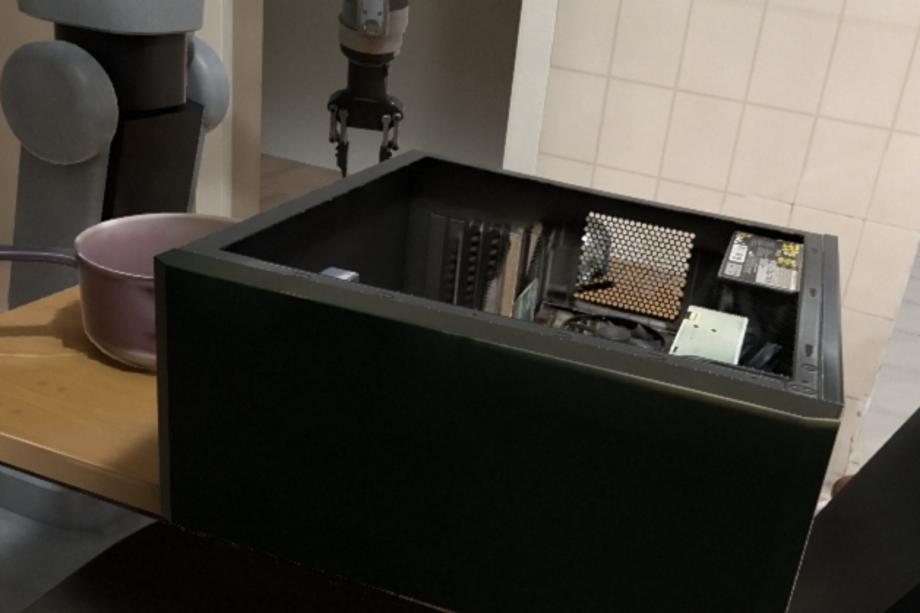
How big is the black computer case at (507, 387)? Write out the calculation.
Actual size ≈ 40.3 cm
Edges: (153, 286), (824, 478)
Size in pixels = sqrt((824 - 153)^2 + (478 - 286)^2) = 698 px
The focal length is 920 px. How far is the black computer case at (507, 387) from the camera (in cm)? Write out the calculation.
Distance = focal length * actual size / size in pixels = 920 * 40.3 / 698 = 53.1 cm
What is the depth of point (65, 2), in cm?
107.4
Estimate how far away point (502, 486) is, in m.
0.54
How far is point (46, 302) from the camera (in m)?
0.91
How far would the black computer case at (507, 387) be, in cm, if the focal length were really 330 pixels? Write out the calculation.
Distance = focal length * actual size / size in pixels = 330 * 40.3 / 698 = 19.1 cm
